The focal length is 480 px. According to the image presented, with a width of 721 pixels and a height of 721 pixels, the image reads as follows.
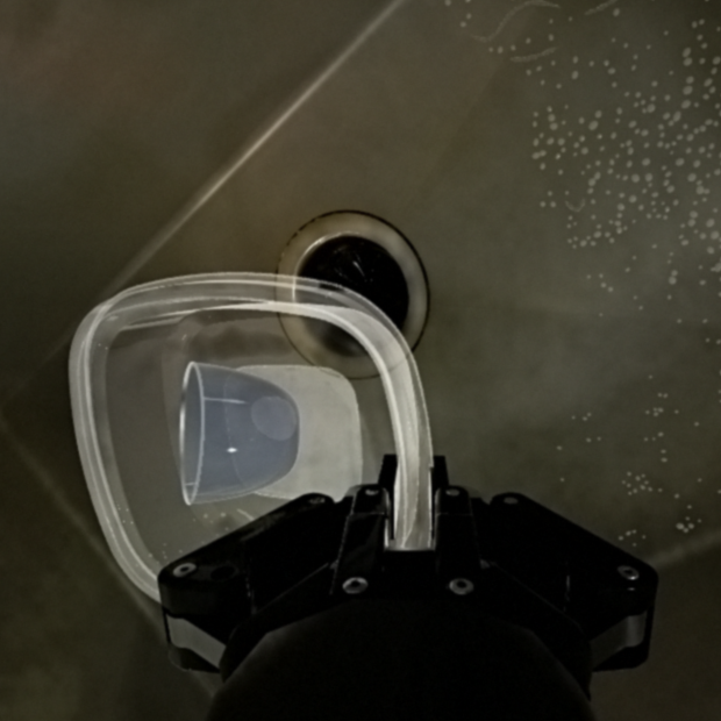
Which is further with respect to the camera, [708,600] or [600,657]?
[708,600]

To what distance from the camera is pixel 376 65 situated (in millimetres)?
310

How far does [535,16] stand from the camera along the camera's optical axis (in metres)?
0.276

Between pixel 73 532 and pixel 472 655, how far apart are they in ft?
1.669

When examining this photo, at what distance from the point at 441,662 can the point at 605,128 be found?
300mm

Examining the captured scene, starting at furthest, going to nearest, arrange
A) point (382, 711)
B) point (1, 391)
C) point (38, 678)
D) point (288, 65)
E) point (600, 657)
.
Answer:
1. point (1, 391)
2. point (38, 678)
3. point (288, 65)
4. point (600, 657)
5. point (382, 711)

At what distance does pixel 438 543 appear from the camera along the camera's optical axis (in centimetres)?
12.5

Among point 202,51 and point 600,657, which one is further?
point 202,51

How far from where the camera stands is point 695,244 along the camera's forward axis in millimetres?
261

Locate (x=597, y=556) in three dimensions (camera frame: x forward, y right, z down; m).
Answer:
(0.119, 0.065, 0.054)

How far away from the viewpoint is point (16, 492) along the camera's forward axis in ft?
1.529

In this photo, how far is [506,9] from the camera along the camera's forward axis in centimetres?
28.0

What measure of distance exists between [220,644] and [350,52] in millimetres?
320

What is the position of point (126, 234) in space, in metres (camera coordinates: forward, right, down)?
(0.364, -0.152, -0.081)

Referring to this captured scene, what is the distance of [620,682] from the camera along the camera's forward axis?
23.6 cm

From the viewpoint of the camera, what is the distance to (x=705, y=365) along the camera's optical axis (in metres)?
0.267

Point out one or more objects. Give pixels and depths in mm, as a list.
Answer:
- blue cup (226, 429): 209 mm

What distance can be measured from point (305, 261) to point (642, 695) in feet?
1.113
